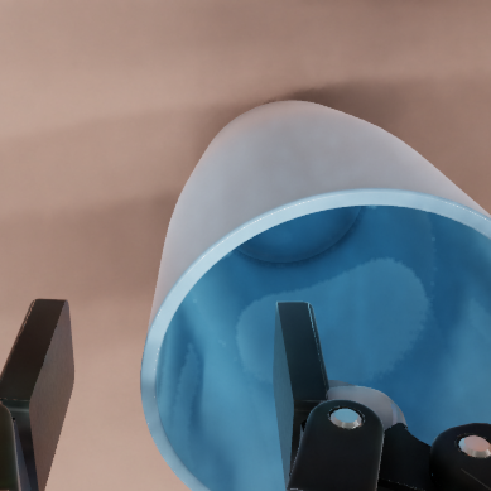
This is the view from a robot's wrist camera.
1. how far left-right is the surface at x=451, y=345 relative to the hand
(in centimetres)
About 6.4 centimetres right.
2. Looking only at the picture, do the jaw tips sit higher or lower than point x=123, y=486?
In the picture, the jaw tips appear higher than point x=123, y=486.
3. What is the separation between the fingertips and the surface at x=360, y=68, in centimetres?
10.5 centimetres.
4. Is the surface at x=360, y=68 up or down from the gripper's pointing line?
The gripper should go up.
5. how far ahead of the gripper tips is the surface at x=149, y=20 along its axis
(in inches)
3.2 inches ahead.
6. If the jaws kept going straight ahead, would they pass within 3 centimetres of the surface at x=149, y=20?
No.
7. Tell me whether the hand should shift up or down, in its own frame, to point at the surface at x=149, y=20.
Go up.
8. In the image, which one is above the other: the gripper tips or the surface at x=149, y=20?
The surface at x=149, y=20 appears above the gripper tips in the image.
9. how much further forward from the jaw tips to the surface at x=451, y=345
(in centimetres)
Something like 1.2 centimetres.
